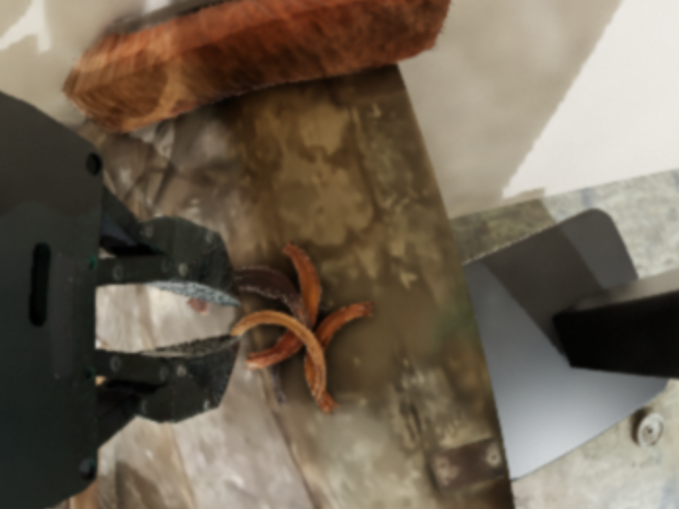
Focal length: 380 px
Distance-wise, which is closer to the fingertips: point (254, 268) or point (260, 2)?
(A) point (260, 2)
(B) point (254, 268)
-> B
